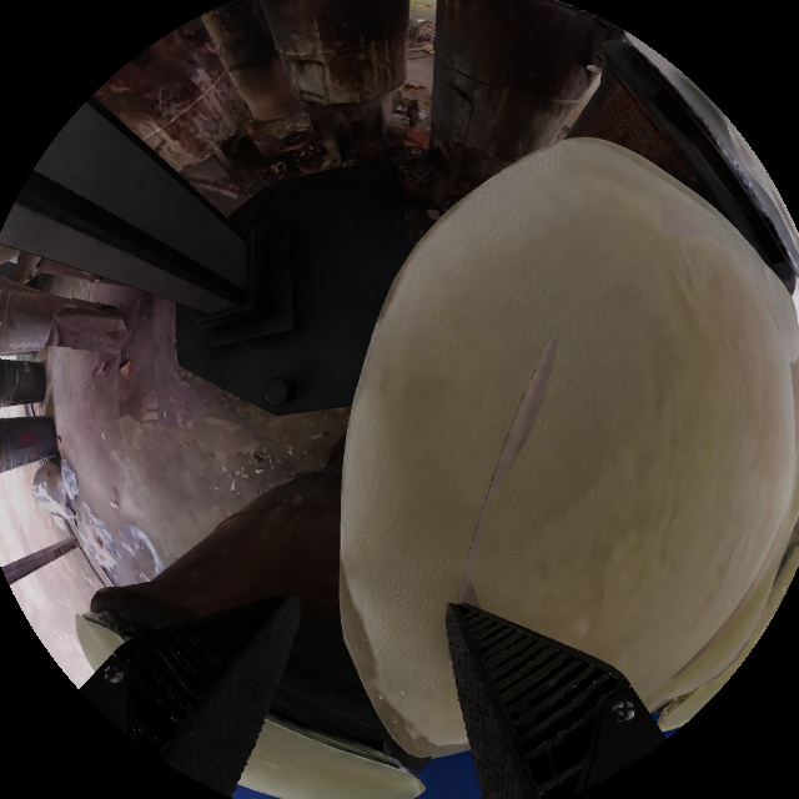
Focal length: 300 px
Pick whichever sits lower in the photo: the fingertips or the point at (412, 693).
The point at (412, 693).
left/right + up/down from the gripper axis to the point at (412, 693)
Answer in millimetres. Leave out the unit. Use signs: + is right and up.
[+14, -64]
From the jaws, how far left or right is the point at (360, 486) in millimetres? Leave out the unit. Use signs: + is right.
-5
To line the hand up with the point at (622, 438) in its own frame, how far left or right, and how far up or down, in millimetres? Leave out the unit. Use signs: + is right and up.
[+81, +50]
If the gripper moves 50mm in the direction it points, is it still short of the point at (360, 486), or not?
No.
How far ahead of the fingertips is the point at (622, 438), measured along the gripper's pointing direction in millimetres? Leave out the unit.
6
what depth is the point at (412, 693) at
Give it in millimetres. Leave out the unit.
84
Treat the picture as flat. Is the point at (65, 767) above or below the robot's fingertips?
Below.
